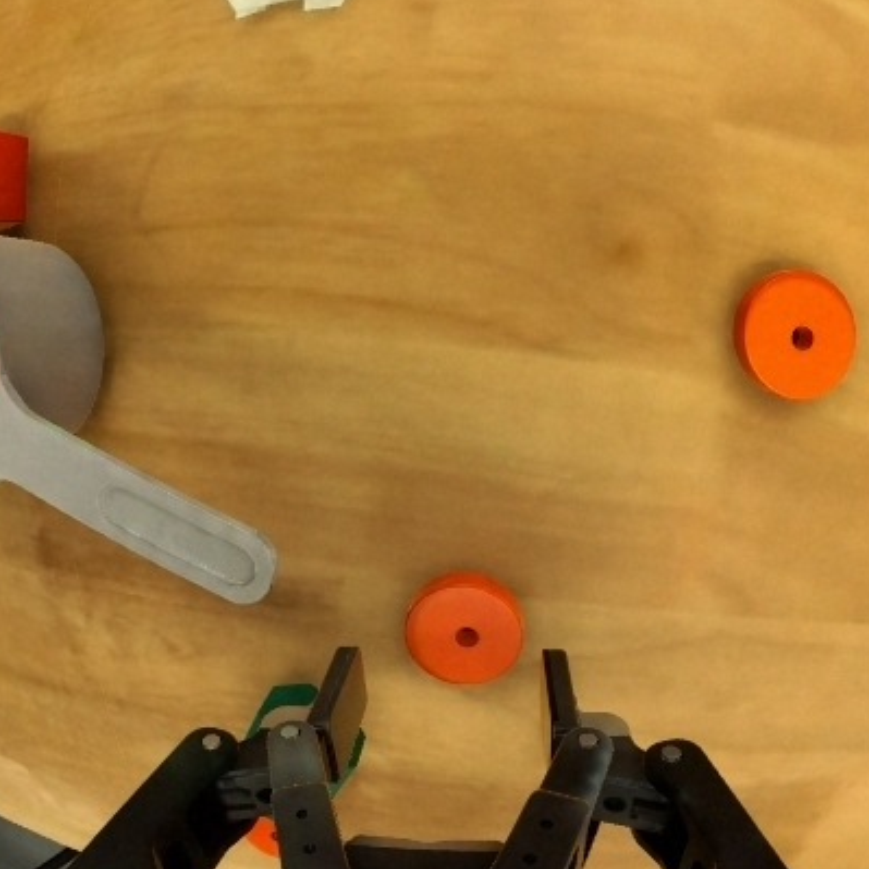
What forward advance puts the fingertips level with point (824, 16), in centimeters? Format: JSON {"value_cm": 1.7}
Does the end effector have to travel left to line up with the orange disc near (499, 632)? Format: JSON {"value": false}
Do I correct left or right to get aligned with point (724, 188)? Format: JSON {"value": "right"}
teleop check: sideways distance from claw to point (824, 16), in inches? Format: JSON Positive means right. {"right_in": 4.5}
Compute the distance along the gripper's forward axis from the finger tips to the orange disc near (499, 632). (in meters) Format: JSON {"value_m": 0.010}
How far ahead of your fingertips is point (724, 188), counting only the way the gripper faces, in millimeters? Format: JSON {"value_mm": 19}
